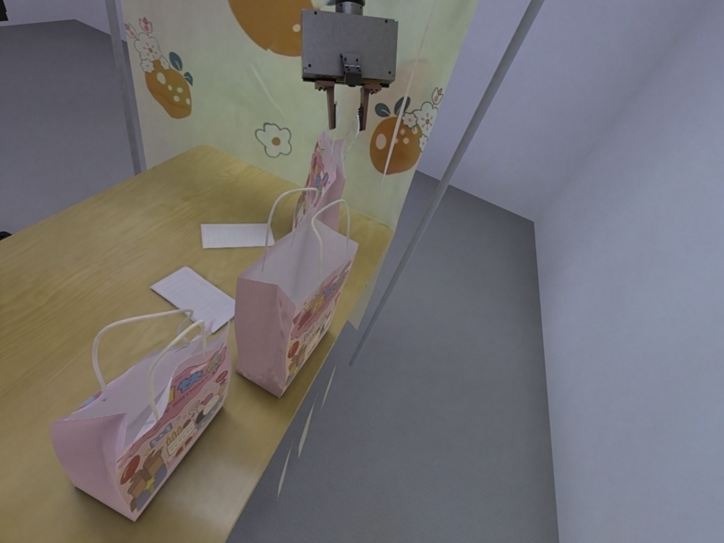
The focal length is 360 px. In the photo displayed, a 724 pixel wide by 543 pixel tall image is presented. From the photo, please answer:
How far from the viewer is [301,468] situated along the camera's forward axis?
1.152m

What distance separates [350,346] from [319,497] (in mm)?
569

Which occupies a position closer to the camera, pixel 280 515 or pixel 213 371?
pixel 213 371

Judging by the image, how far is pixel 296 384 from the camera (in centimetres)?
55.3

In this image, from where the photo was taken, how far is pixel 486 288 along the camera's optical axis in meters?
2.063

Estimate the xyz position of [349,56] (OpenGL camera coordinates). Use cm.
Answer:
(-1.9, 32.3, -54.1)

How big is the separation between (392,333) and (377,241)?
2.834ft

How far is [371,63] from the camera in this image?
55.3 cm

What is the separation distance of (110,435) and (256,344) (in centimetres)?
20.2

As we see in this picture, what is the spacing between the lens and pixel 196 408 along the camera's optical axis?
405 millimetres

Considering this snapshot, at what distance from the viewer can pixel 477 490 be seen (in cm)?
125.9

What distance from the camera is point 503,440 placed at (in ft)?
4.665

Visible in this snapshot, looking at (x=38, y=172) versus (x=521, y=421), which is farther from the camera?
(x=38, y=172)

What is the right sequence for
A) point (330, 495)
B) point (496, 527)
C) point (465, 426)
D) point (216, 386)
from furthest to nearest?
point (465, 426), point (496, 527), point (330, 495), point (216, 386)

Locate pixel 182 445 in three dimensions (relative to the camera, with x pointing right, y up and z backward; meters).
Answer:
(-0.206, -0.200, -0.414)

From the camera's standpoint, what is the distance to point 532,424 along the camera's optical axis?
151.4 centimetres

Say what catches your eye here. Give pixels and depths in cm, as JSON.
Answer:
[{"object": "white paper slip", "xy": [218, 237], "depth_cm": 71.7}, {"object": "pink paper bag", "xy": [321, 178], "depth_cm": 63.0}]

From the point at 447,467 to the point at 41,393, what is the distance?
1.222 m
